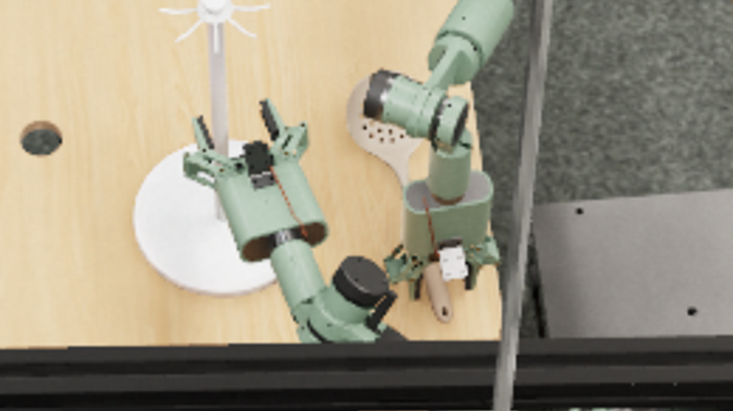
Q1. Find the real distance, not the image one, between the surface at (125, 251) and the surface at (243, 198). In m, please. Return JSON.
A1. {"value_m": 0.37}

Q2. Any idea how far the surface at (4, 4) is from the surface at (449, 111) in m? Return JSON.
A2. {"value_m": 0.78}

Q3. What's the range from the camera to the surface at (243, 198) in m? Return JSON.
A3. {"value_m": 4.21}

